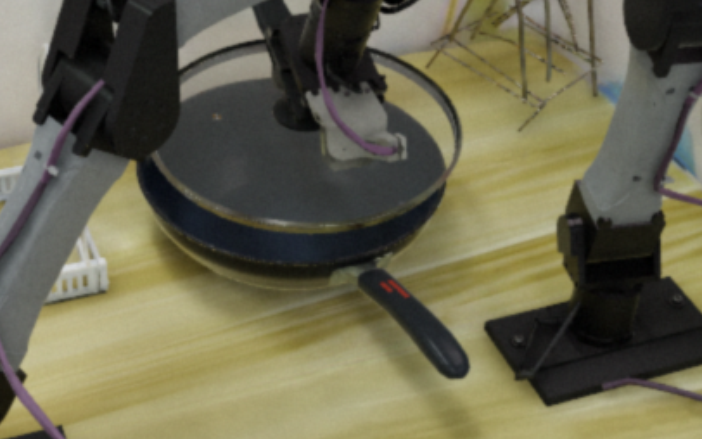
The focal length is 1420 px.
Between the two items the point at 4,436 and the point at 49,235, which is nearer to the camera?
the point at 49,235

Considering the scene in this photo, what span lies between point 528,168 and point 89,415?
0.589m

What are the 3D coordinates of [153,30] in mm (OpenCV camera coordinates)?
(-140, -134, 1005)

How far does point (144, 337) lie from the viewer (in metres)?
1.338

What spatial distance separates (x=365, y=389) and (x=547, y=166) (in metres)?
0.414

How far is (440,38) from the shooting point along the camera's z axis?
1.714 metres

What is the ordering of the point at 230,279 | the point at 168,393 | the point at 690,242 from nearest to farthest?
the point at 168,393 → the point at 230,279 → the point at 690,242

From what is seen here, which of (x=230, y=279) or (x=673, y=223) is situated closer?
(x=230, y=279)

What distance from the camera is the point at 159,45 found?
3.340 ft

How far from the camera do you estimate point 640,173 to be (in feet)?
4.037

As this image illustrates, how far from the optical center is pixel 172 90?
1.051 metres

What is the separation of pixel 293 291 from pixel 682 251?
414 millimetres

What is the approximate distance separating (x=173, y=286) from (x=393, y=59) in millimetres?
330

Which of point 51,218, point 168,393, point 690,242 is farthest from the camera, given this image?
point 690,242

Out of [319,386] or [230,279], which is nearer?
[319,386]

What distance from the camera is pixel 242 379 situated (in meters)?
1.305

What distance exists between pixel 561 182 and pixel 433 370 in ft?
1.115

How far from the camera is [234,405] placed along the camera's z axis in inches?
50.36

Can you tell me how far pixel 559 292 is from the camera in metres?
1.429

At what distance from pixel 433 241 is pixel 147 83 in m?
0.521

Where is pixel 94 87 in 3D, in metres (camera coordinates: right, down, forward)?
(-0.187, -0.097, 1.037)

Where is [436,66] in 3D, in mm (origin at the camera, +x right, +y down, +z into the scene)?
(104, -186, 1739)

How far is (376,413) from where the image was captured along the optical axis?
4.210 ft
